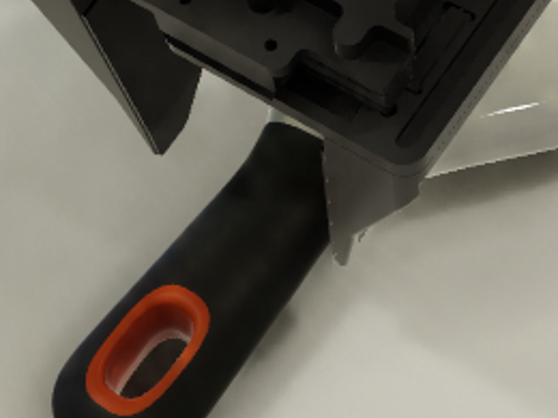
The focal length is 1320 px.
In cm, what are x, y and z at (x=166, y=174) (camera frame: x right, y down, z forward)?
(-3.3, -1.0, 38.8)

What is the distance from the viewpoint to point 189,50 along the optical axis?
10.47 inches

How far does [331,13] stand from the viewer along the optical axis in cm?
24.9

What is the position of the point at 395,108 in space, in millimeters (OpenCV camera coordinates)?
(22, -19, 255)

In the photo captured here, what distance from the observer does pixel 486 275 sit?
0.371 meters

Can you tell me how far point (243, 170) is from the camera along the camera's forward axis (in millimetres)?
353

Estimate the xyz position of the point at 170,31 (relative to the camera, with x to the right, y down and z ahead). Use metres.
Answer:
(-0.022, -0.036, 0.265)

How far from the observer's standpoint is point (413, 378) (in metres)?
0.351

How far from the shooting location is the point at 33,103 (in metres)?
0.403

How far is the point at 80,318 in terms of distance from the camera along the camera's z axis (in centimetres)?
35.9

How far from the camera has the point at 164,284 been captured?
33.1 centimetres

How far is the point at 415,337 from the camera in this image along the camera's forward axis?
1.175 ft
